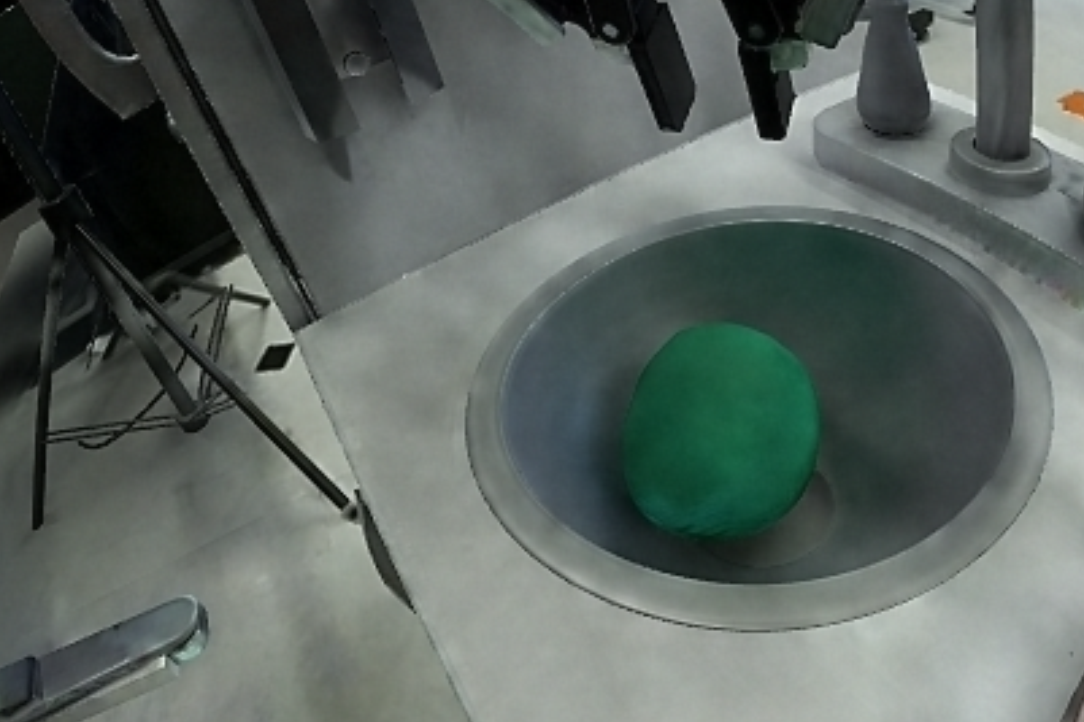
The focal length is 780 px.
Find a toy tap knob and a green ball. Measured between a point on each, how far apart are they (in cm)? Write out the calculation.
Toy tap knob: pixel (890, 77), depth ~ 21.9 cm
Green ball: pixel (758, 431), depth ~ 19.7 cm
Difference across the image ~ 14.1 cm
Depth difference = 21.9 - 19.7 = 2.2 cm
Distance = sqrt(difference across the image**2 + depth difference**2) = sqrt(14.1**2 + 2.2**2) = 14.3 cm
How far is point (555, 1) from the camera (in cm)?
18.8
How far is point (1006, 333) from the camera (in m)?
0.174
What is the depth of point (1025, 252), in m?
0.183
